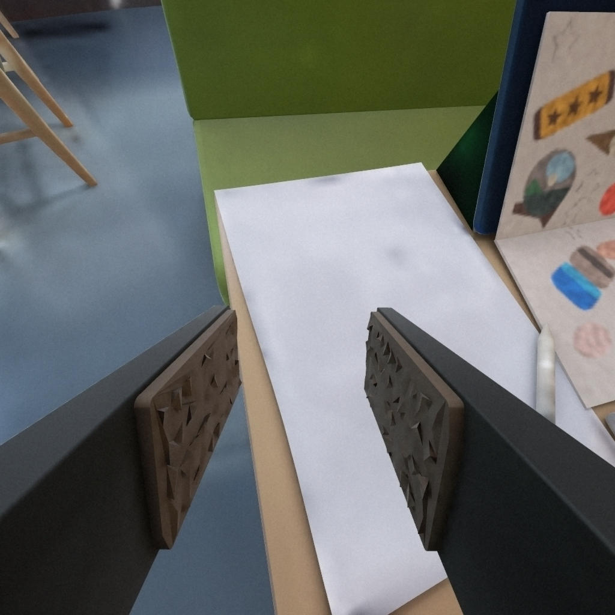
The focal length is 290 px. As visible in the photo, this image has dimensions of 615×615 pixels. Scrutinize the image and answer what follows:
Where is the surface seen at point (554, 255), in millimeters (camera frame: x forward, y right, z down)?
(256, 220, -46)

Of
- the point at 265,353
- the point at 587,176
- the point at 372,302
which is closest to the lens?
the point at 265,353

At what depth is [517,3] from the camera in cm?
18.6

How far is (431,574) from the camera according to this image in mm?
155

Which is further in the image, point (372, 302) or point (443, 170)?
point (443, 170)

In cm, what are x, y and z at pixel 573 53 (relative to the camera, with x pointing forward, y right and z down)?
(20.0, 18.5, -17.7)

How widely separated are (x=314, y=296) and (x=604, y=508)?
0.198 meters

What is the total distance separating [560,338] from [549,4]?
22.8 cm

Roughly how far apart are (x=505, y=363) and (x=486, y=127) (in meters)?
0.185

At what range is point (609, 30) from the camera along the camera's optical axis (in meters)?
0.200

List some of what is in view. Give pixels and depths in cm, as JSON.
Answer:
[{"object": "chair", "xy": [40, 128], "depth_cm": 89.8}, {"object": "whitish-grey pen", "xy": [548, 384], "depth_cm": 20.0}]

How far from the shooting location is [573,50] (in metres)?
0.199

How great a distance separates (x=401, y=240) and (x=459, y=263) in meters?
0.053

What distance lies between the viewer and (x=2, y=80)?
2.541 ft

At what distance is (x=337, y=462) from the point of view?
0.171m

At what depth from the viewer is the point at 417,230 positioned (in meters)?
0.256

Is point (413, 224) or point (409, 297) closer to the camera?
point (409, 297)

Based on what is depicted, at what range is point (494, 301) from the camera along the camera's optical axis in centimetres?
23.5
